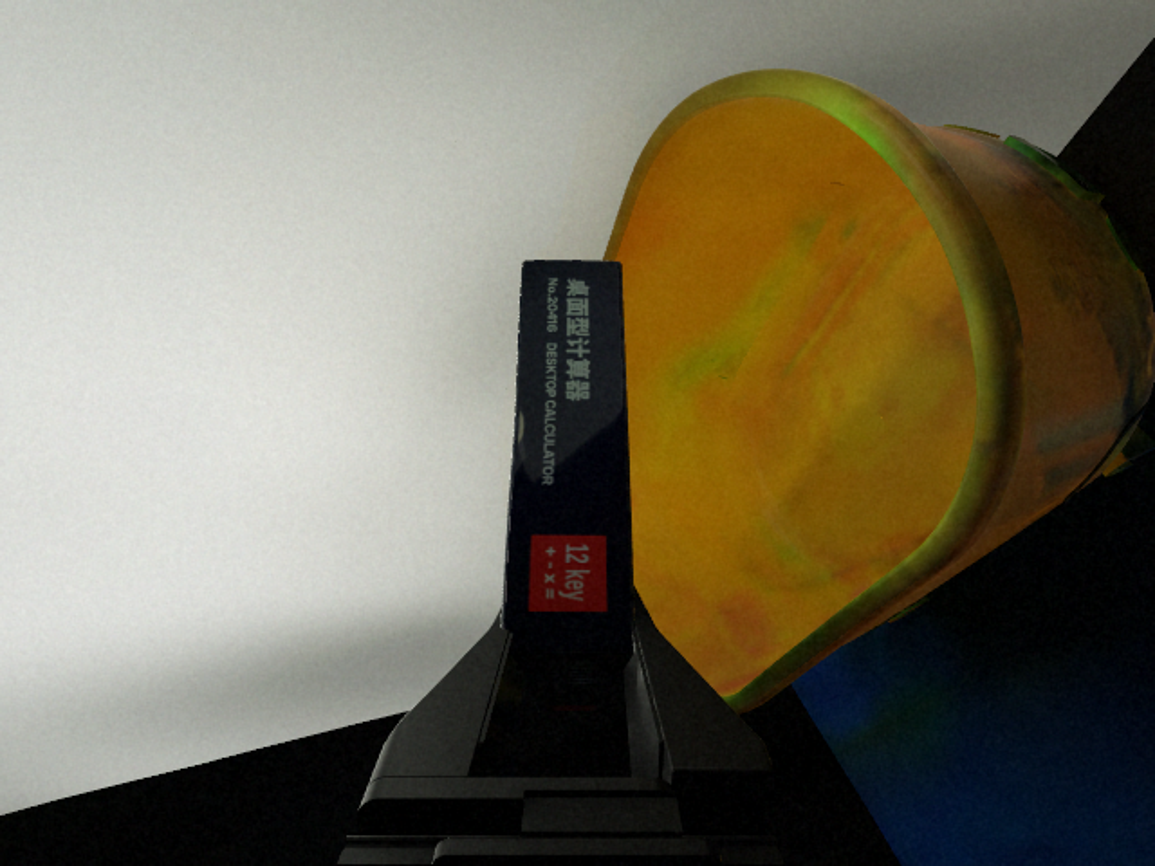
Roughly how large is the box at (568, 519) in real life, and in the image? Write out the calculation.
Actual size ≈ 18.1 cm
Edges: (568, 259), (568, 712)
Size in the image = 712 − 259 = 453 px
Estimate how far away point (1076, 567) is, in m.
0.297
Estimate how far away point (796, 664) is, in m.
0.264
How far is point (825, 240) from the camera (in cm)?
37.4
